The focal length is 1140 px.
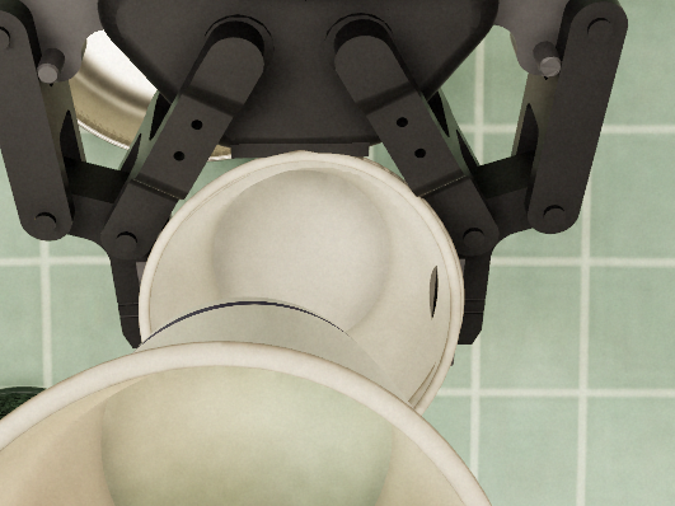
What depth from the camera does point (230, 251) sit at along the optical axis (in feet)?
1.11

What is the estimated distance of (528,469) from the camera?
425mm

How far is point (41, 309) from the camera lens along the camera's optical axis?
411 millimetres

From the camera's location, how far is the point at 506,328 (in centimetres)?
41.7

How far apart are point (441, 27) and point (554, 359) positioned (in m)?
0.21

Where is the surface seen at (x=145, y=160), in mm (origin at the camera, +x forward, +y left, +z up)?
(246, 42, 20)

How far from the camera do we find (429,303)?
290 millimetres

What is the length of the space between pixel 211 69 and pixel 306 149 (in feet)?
0.11

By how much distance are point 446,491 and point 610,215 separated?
0.877ft

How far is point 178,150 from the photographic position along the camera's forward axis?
0.24m

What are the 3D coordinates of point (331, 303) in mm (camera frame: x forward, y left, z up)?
(342, 2, -15)

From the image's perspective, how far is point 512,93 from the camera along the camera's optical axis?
40.5 cm

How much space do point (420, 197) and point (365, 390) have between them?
14.1 cm

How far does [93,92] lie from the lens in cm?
39.3

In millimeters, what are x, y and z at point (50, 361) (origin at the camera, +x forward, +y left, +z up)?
(414, 104, -39)

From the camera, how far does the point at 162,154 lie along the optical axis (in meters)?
0.24
